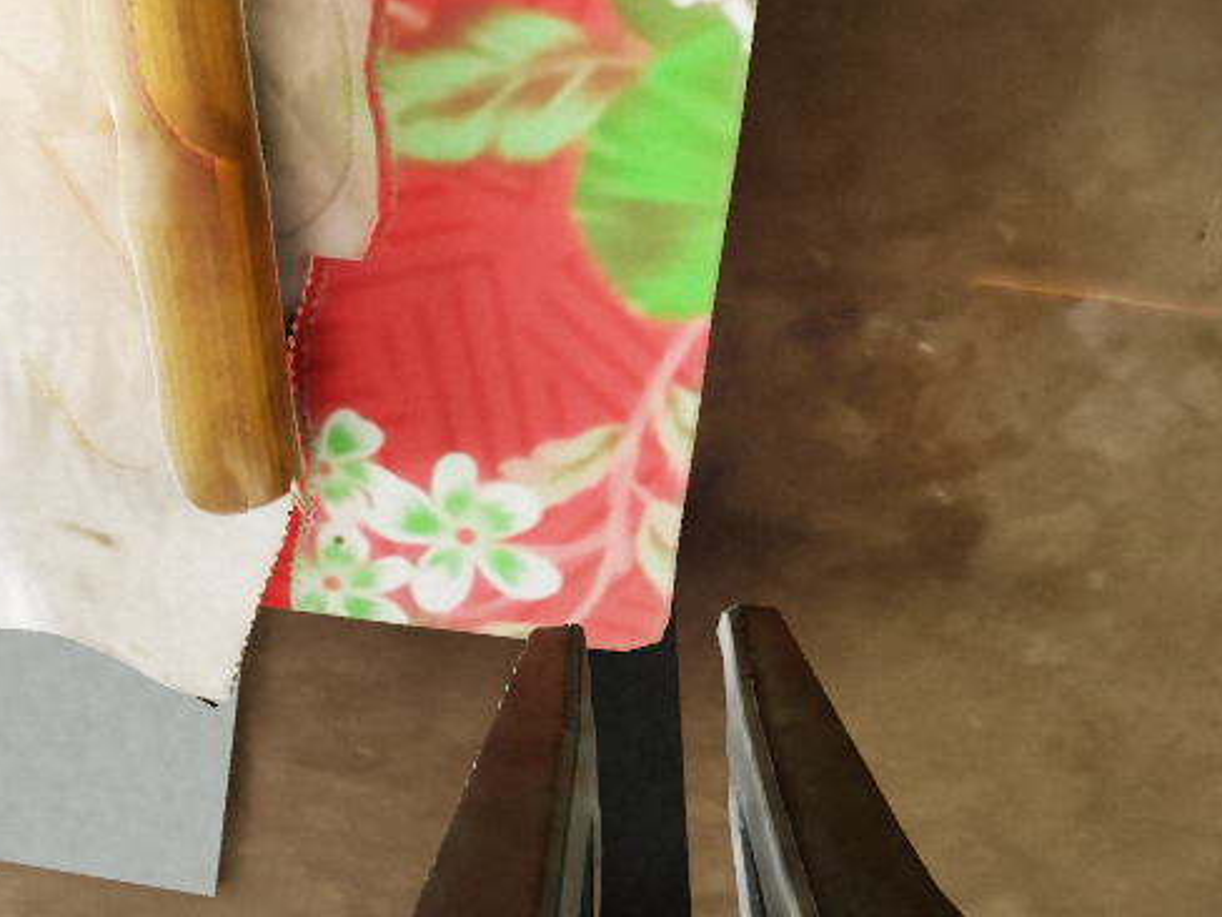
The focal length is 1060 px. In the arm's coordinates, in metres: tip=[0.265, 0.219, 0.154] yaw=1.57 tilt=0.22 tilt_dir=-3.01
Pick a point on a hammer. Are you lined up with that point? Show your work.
Hammer: pixel (179, 108)
Spot straight below the gripper: (643, 254)
Offset right in the image ≈ -0.074 m
Offset up in the image ≈ 0.038 m
Image right, in the arm's axes = (cos(yaw), sin(yaw)) = (cos(1.57), sin(1.57)) = (0.001, 1.000)
Image up, in the arm's axes = (-sin(yaw), cos(yaw)) = (-1.000, 0.001)
Move = offset right × image right + offset up × image up = -0.074 × (0.001, 1.000) + 0.038 × (-1.000, 0.001) = (-0.038, -0.074) m
Goal = tip + move = (0.265, 0.219) + (-0.038, -0.074) = (0.227, 0.145) m
Distance to move = √((-0.038)² + (-0.074)²) = 0.083 m
Lined up (within 0.02 m)? 0.083 ≥ 0.02, so no
